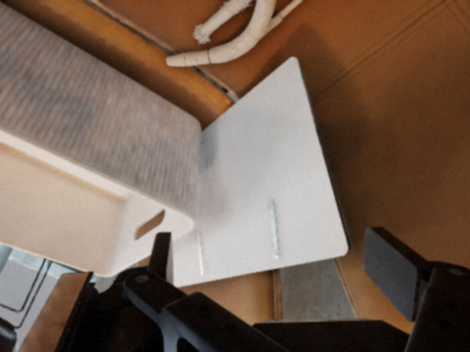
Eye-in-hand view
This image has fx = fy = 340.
To be level with the white rope @ <208, 26>, the gripper must still advance 23.5 cm.
The hand-frame displacement from the fingertips to the surface at <360, 244> is 11.3 cm right, 6.4 cm down and 12.7 cm forward.
Depth-wise, along the approach, the surface at <420, 227> lies in front of the fingers by 10.3 cm.
The side-to-side move that centers the gripper on the white rope @ <208, 26> is 2.2 cm left.
